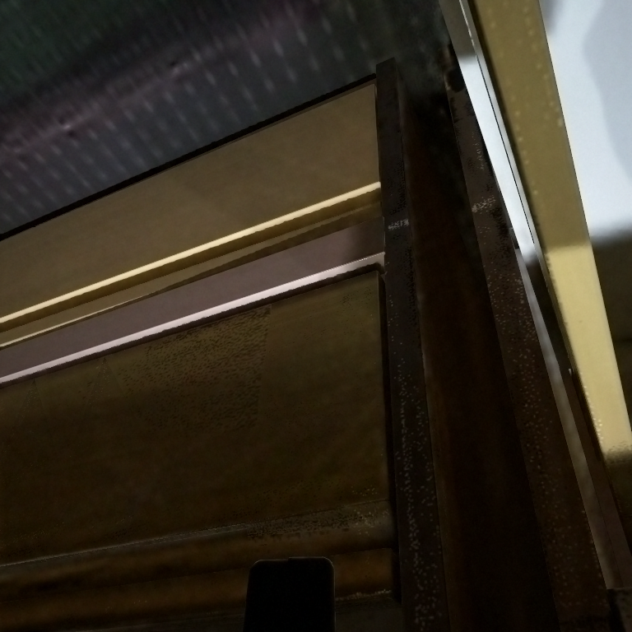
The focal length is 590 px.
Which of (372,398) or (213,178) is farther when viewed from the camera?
(213,178)

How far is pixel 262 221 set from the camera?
18.99 inches

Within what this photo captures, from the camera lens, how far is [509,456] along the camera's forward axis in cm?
58.1

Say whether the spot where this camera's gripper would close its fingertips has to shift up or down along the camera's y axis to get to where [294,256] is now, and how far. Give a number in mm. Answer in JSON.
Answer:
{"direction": "up", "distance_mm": 87}

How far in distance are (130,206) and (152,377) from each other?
0.868 feet

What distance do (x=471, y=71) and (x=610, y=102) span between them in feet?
0.23

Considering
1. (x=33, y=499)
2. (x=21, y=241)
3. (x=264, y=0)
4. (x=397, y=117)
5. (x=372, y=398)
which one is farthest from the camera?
(x=21, y=241)

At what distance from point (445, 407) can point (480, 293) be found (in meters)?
0.44

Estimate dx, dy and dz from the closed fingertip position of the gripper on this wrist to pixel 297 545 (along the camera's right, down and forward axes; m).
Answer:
(-0.005, 0.070, 0.196)

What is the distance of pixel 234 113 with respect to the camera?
2.014ft

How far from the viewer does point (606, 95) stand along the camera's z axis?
27.4cm

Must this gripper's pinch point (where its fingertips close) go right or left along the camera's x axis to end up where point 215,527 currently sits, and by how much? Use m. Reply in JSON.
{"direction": "left", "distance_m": 0.049}

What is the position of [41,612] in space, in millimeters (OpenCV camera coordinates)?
(-152, 165, 326)

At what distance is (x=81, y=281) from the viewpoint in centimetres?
55.7

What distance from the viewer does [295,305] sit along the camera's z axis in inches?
15.69

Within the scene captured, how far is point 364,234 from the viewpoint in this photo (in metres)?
0.41

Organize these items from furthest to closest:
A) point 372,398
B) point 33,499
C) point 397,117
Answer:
point 397,117 → point 33,499 → point 372,398

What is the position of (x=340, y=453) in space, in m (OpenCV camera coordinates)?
(0.013, 0.071, 0.305)

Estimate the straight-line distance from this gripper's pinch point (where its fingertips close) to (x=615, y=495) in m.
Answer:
0.21

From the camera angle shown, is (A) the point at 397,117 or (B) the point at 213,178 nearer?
(A) the point at 397,117

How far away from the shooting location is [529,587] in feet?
1.52

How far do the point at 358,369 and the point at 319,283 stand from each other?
93mm

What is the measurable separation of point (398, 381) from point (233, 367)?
4.77 inches

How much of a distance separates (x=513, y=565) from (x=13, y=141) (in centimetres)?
64.5

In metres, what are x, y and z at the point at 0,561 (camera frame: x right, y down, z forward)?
(-0.197, 0.154, 0.367)

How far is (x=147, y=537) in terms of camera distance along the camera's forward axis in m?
0.33

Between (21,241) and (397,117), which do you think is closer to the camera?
(397,117)
